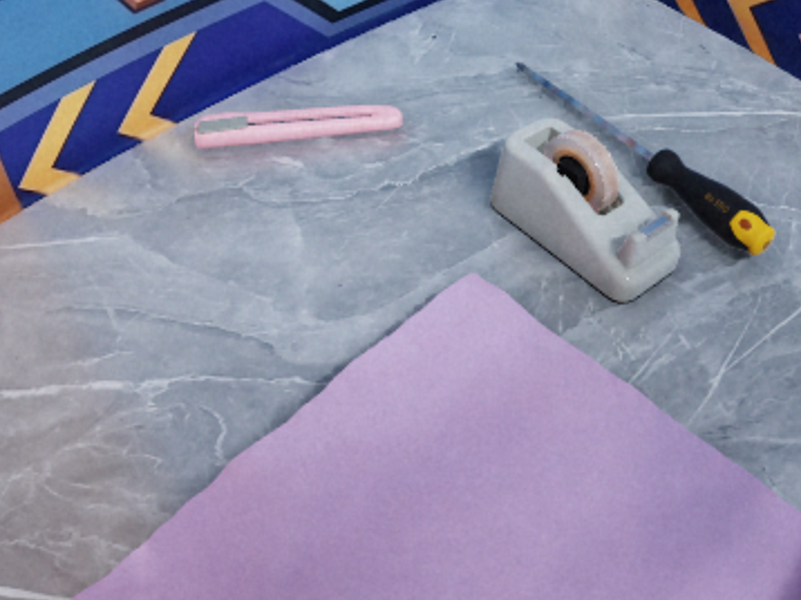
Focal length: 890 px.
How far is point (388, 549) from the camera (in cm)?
41.3
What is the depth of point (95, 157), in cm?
59.4
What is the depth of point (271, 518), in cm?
41.9
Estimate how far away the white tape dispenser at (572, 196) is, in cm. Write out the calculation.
Real size: about 12.5 cm
Endpoints: (503, 142), (671, 273)
Apparent size = sqrt((671 - 503)^2 + (273 - 142)^2) = 213 px
Depth = focal length * real size / apparent size = 890 * 12.5 / 213 = 52.2 cm
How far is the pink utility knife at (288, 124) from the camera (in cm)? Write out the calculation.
Real size: about 14.1 cm
Endpoints: (194, 132), (400, 115)
Apparent size = sqrt((400 - 194)^2 + (132 - 115)^2) = 207 px
Depth = focal length * real size / apparent size = 890 * 14.1 / 207 = 60.6 cm
